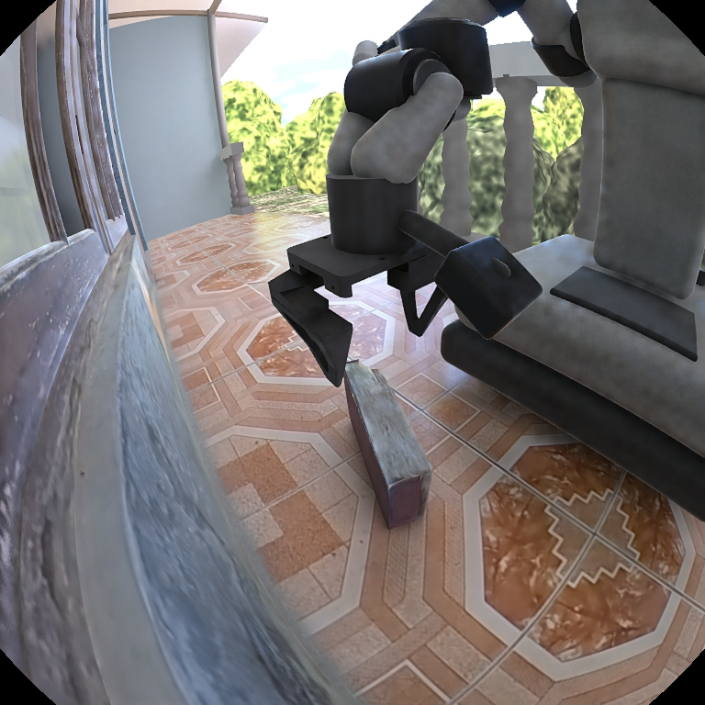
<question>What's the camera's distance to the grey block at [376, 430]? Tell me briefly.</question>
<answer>About 30.4 cm.</answer>
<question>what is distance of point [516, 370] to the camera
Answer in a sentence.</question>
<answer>It's about 36.5 cm away.</answer>
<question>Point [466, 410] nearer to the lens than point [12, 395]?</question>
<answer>no</answer>
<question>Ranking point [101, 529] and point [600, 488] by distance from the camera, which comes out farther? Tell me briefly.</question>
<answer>point [600, 488]</answer>
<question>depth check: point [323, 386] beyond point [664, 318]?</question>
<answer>yes</answer>
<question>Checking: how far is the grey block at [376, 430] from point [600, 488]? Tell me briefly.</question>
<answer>Best guess: 30.9 cm.</answer>
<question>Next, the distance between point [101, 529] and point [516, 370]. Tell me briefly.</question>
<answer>Looks like 42.1 cm.</answer>
